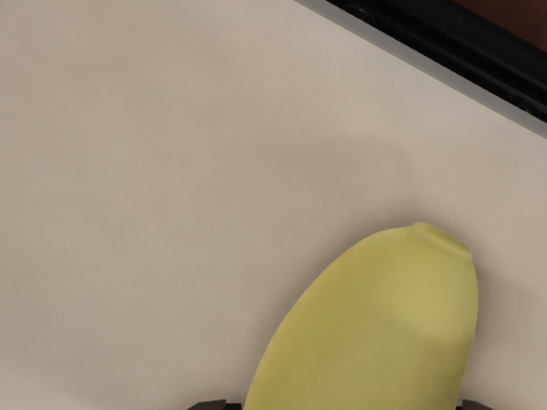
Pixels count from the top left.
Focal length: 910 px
Input: Who's closer to the camera, the spot at 18,258 or the yellow banana at 350,366?
Output: the yellow banana at 350,366
Input: How far from the camera would you say the spot at 19,35 is? A rough figure will do. Don't use digits.
Output: six inches
Input: The spot at 341,208 — depth? A rough figure will do. Don't use digits.
Output: six inches
Input: How far from the yellow banana at 350,366 is the spot at 33,72? A rough figure will do. Don't use digits.
Output: three inches
